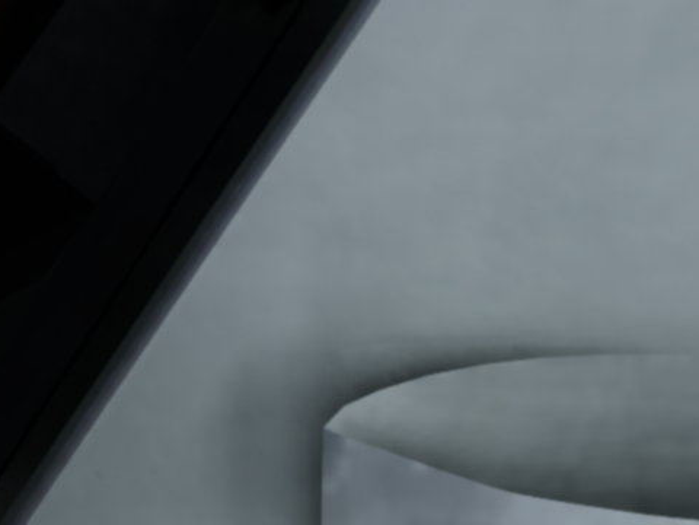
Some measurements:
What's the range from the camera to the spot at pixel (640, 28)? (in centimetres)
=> The distance between the lens and the spot at pixel (640, 28) is 14.7 centimeters.
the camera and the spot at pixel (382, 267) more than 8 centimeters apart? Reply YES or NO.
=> YES
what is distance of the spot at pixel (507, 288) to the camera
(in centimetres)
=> The distance from the camera to the spot at pixel (507, 288) is 15.5 centimeters.
